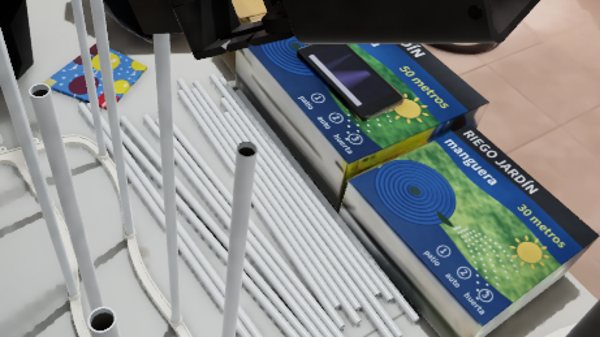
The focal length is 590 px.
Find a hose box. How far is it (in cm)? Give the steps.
Pixel: (437, 236)
Edges: (406, 153), (530, 299)
Size in pixels = √((530 - 406)² + (299 - 153)²) = 192 px
True size ≈ 25.2 cm
Distance from the camera = focal length · true size / size in pixels = 590 · 25.2 / 192 = 77.4 cm
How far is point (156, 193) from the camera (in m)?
0.874
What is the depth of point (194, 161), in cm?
92.4
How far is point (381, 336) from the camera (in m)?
0.776
